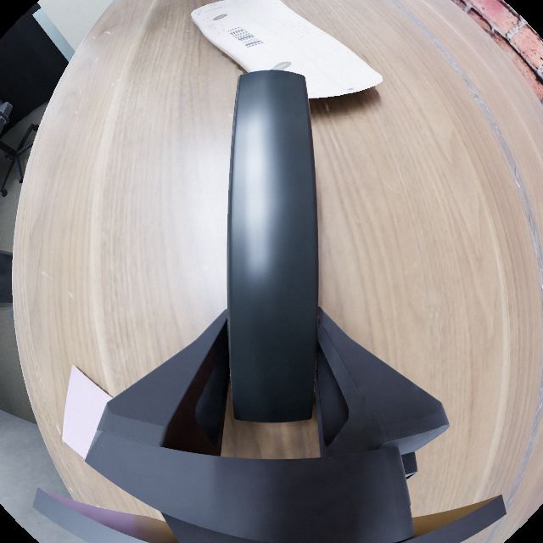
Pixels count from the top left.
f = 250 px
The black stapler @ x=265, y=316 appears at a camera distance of 8 centimetres.
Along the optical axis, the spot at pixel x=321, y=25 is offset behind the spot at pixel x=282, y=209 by 8 centimetres.
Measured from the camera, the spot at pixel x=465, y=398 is 12 centimetres away.
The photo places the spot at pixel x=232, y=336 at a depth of 8 centimetres.
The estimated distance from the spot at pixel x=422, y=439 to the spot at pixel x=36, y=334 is 23 centimetres.
